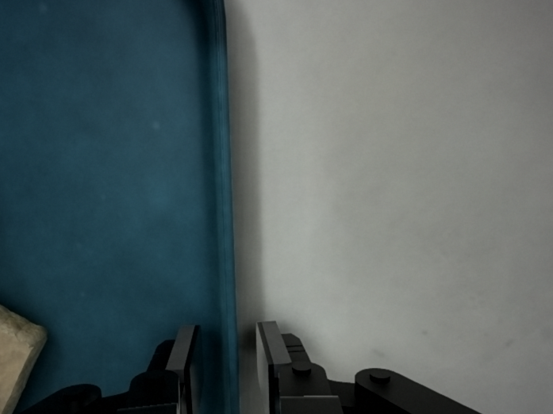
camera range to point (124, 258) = 161 millimeters
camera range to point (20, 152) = 158 millimeters
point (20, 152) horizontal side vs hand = left
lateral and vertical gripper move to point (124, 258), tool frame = left by 38 millimeters and up by 31 millimeters
